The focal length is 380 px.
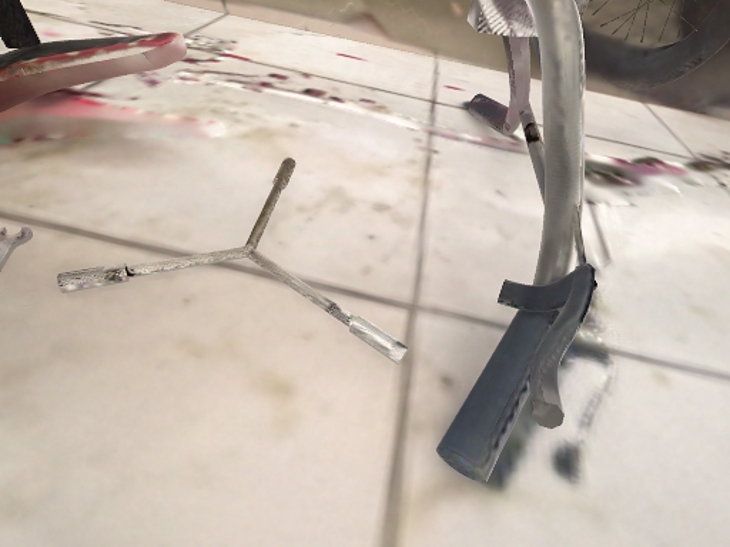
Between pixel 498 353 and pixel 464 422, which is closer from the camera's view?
pixel 464 422

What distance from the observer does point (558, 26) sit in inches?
9.46

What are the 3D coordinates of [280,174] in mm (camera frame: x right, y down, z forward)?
(-85, -99, 384)

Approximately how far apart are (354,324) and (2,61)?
404 millimetres

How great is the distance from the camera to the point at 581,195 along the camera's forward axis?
267mm

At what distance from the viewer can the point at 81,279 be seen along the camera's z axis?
264 mm

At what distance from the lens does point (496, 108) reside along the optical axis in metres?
0.548

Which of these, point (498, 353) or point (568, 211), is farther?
point (568, 211)

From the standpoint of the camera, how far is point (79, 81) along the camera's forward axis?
1.202ft

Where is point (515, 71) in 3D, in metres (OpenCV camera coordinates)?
(0.150, -0.201, 0.380)

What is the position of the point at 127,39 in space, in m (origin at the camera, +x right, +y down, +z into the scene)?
(-0.220, -0.217, 0.354)

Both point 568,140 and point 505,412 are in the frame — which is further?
point 568,140

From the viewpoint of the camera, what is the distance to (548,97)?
0.250m

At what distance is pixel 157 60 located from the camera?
359 mm

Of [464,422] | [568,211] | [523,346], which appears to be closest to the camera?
[464,422]

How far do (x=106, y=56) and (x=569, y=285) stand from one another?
0.430 meters

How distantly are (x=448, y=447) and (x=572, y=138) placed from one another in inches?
8.22

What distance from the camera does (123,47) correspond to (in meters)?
0.344

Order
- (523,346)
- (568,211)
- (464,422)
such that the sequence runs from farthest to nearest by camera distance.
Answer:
(568,211) > (523,346) > (464,422)

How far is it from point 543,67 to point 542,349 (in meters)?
0.184

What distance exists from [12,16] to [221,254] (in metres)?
0.288

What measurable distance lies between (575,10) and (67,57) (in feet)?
1.356

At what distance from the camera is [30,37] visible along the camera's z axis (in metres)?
0.349
